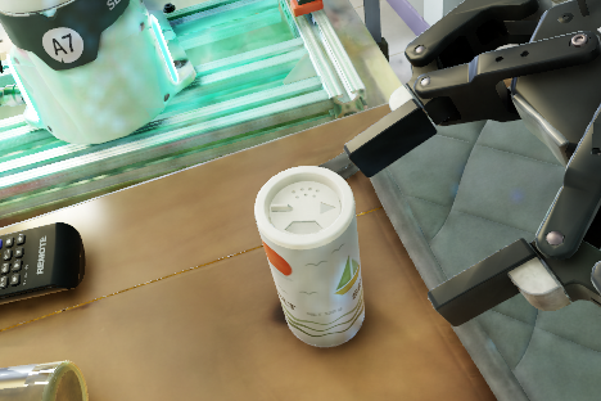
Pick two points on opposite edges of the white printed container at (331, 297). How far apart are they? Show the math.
Physical size ≈ 3.9 cm
Edges: (268, 261), (359, 252)
Apparent size = √((359 - 268)² + (261 - 252)²) = 91 px
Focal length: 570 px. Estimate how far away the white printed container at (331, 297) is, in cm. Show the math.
Depth = focal length · physical size / apparent size = 570 · 3.9 / 91 = 24.4 cm
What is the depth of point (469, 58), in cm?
26.0
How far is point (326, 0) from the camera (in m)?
0.724
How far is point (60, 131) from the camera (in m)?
0.565
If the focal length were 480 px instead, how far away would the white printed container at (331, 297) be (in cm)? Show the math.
Depth = focal length · physical size / apparent size = 480 · 3.9 / 91 = 20.6 cm
